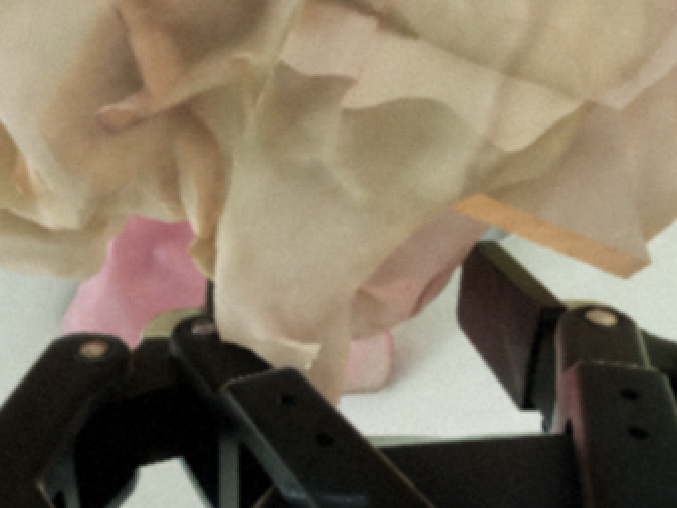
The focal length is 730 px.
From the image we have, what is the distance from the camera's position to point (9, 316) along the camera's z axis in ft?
1.30

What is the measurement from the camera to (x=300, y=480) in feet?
0.27

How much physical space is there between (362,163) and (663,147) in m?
0.05

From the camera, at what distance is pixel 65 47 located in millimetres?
92

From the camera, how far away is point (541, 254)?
0.39m

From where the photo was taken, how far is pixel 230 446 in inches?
3.98

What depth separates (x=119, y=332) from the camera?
365mm

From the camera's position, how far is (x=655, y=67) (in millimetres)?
119

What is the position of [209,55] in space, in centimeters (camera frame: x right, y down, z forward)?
(-2.0, -3.1, 11.1)

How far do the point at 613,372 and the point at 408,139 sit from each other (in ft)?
0.14

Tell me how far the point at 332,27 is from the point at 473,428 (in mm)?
240

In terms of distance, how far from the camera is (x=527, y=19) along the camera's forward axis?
0.10 m

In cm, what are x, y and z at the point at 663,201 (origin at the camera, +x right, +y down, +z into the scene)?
(5.3, -0.9, 13.1)

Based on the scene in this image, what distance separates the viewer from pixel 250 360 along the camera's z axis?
112 mm

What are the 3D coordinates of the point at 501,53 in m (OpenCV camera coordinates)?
(0.022, -0.028, 0.106)

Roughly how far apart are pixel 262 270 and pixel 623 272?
2.27 inches

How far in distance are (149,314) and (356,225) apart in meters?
0.28

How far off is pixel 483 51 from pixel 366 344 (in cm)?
27.6
